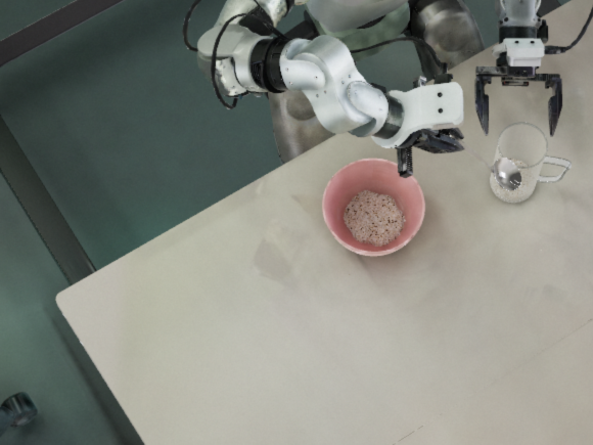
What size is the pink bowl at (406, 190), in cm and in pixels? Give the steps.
Physical size ~ 13.4 cm
Edge pixels: (322, 207), (425, 207)
Apparent size = 425 - 322 = 103 px
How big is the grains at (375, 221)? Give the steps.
Physical size ~ 8.1 cm
Edge pixels: (357, 194), (389, 242)
Apparent size = sqrt((389 - 357)**2 + (242 - 194)**2) = 58 px
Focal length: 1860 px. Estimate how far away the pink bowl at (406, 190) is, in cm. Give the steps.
Distance from the camera = focal length * physical size / apparent size = 1860 * 13.4 / 103 = 242.0 cm
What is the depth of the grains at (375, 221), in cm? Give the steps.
Distance from the camera = focal length * physical size / apparent size = 1860 * 8.1 / 58 = 259.8 cm
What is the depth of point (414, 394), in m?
2.383
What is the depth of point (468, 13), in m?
2.695
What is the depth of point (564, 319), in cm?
242.3
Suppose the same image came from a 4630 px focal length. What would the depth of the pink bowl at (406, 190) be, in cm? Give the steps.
Distance from the camera = focal length * physical size / apparent size = 4630 * 13.4 / 103 = 602.3 cm
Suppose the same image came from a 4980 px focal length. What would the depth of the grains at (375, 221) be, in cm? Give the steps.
Distance from the camera = focal length * physical size / apparent size = 4980 * 8.1 / 58 = 695.5 cm
